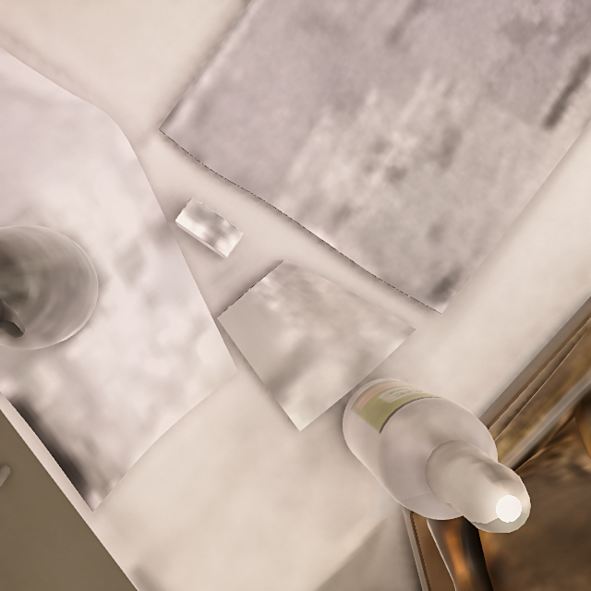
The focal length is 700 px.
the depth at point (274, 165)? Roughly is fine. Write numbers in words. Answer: fifty-two centimetres
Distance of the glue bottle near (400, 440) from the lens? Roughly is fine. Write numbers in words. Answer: forty centimetres
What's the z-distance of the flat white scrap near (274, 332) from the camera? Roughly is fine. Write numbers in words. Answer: fifty-one centimetres
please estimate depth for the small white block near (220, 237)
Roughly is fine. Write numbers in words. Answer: fifty centimetres
